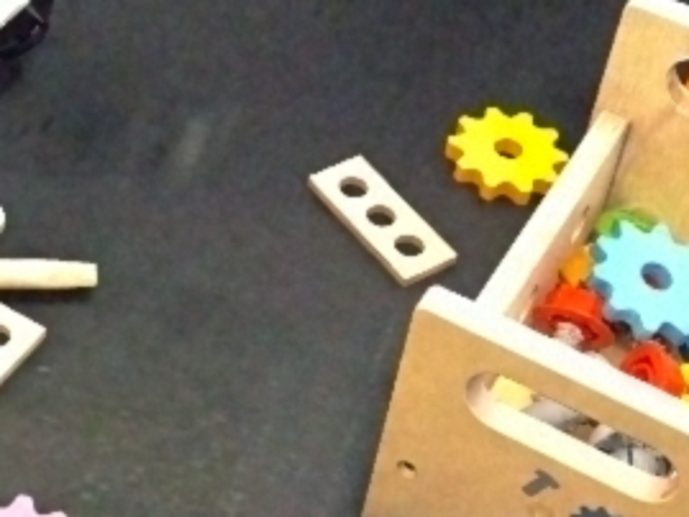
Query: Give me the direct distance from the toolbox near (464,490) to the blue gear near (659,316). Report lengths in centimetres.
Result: 12.6 cm
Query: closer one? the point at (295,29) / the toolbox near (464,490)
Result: The toolbox near (464,490)
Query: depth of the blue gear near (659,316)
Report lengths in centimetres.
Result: 77.0 cm
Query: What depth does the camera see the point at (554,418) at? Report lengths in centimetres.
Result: 74.8 cm
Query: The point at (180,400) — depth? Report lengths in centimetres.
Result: 76.8 cm
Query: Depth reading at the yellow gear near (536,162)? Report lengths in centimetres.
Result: 87.5 cm
